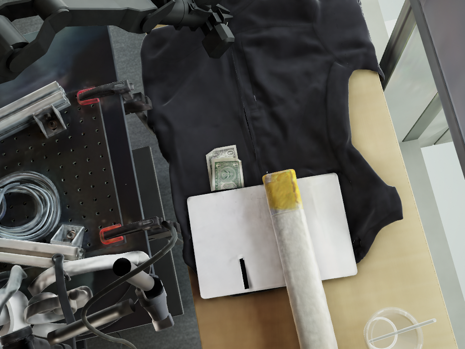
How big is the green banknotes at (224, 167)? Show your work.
Actual span: about 8.7 cm
Edges: (221, 147), (227, 188)
Span in pixels = sqrt((227 - 221)^2 + (188 - 147)^2) = 41 px
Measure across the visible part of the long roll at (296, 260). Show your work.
Actual span: about 6.2 cm
Edges: (282, 264), (315, 257)
Span in pixels = sqrt((315 - 282)^2 + (264 - 257)^2) = 34 px
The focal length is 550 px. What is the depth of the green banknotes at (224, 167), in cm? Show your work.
Distance = focal length * actual span / span in pixels = 550 * 8.7 / 41 = 116.7 cm
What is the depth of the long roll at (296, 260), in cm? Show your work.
Distance = focal length * actual span / span in pixels = 550 * 6.2 / 34 = 100.3 cm
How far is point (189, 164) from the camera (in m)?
1.101
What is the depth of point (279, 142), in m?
1.107
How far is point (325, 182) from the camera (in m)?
1.077
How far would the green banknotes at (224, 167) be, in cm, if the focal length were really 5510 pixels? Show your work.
Distance = focal length * actual span / span in pixels = 5510 * 8.7 / 41 = 1169.2 cm
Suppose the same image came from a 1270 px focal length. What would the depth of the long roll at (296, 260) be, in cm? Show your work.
Distance = focal length * actual span / span in pixels = 1270 * 6.2 / 34 = 231.6 cm
